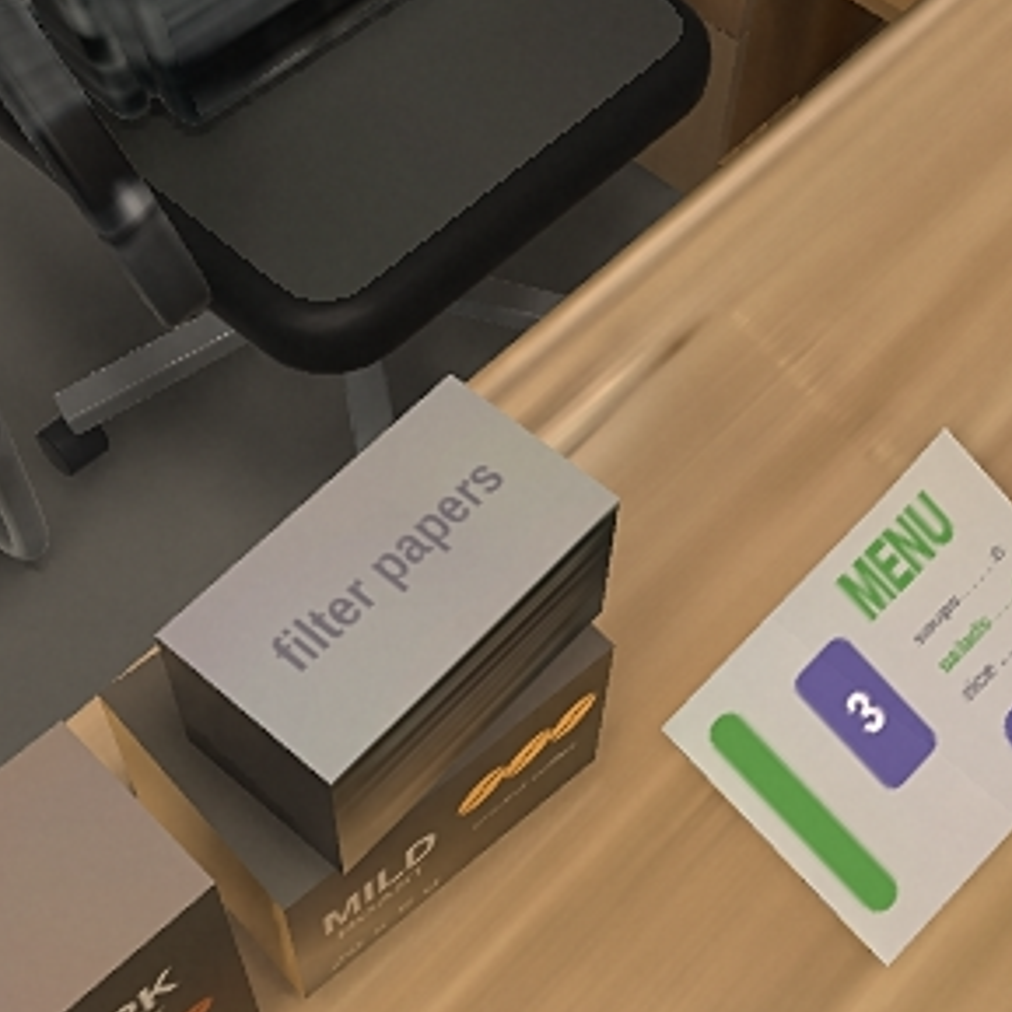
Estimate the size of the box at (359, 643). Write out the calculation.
True size ~ 14.8 cm
Endpoints: (229, 777), (549, 448)
Size in the image = sqrt((549 - 229)**2 + (777 - 448)**2) = 459 px
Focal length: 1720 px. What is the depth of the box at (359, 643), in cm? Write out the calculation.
Distance from the camera = focal length * true size / size in the image = 1720 * 14.8 / 459 = 55.5 cm
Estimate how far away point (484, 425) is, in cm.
56.2
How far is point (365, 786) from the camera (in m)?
0.52
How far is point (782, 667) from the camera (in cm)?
71.6
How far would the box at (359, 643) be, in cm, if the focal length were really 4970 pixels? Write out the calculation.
Distance from the camera = focal length * true size / size in the image = 4970 * 14.8 / 459 = 160.3 cm
